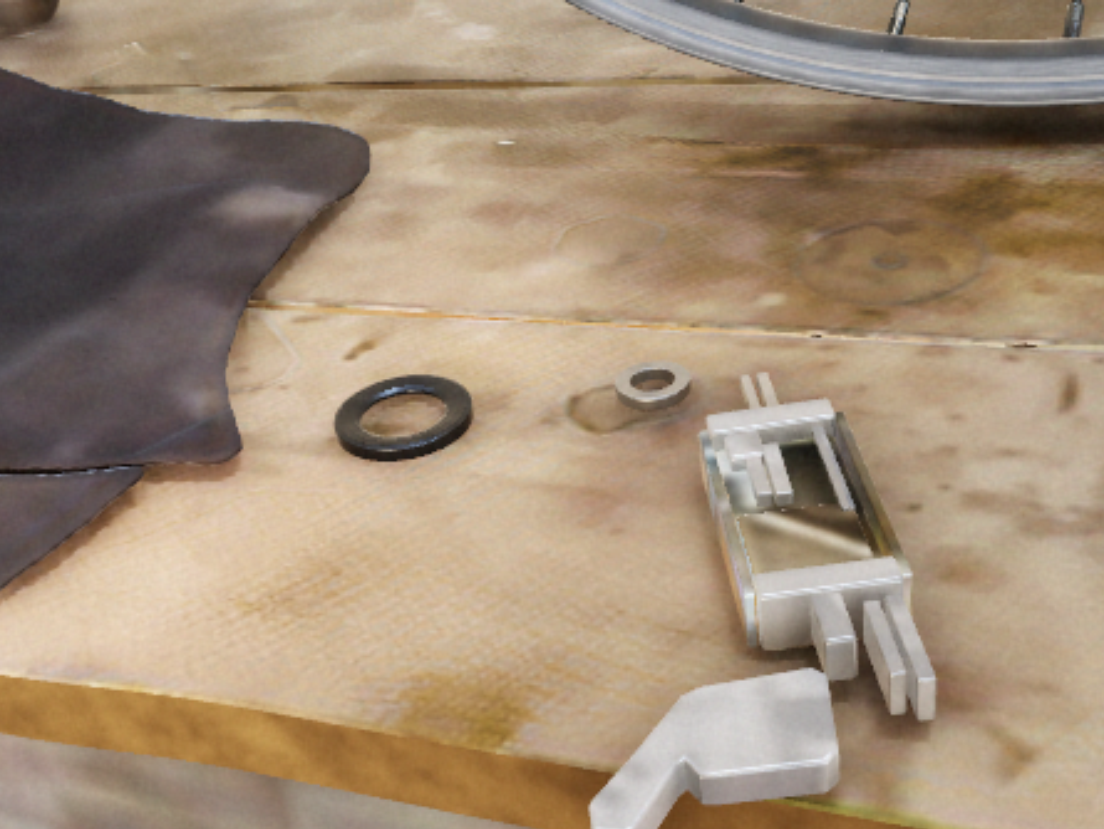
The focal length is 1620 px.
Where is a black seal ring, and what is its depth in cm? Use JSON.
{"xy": [455, 425], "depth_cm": 34.3}
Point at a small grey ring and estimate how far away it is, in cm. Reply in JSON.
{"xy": [626, 380], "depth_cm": 34.4}
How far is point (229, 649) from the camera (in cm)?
30.1
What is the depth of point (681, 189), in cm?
42.3
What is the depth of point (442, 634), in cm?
29.3
